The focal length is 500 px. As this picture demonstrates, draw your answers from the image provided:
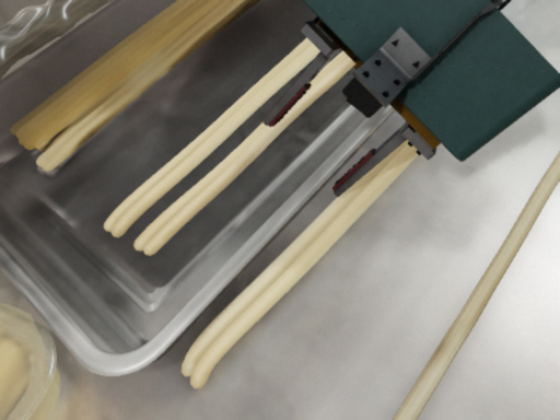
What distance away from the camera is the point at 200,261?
1.211 ft

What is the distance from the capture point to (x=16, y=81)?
0.487 m

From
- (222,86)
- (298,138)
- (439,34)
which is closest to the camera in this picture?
(439,34)

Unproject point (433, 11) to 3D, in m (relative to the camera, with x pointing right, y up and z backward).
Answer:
(0.089, 0.115, -0.289)

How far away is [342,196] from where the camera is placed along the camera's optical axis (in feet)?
1.217

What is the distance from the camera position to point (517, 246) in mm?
324

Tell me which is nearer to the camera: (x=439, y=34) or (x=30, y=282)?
(x=439, y=34)

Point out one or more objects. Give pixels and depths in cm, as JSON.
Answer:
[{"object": "long pale dough strand", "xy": [502, 263], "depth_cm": 31.8}]

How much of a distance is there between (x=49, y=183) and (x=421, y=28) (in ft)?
1.105

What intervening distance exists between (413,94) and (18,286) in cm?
28.8

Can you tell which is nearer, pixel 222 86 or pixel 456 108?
pixel 456 108

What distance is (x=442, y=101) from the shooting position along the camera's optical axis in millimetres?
306

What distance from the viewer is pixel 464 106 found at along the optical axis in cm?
30.3

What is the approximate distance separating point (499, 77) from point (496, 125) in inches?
1.12

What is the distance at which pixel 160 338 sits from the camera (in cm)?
29.2

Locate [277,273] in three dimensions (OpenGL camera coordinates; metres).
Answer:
(-0.002, -0.044, -0.344)

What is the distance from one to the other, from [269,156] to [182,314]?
0.167 meters

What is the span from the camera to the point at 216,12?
21.49 inches
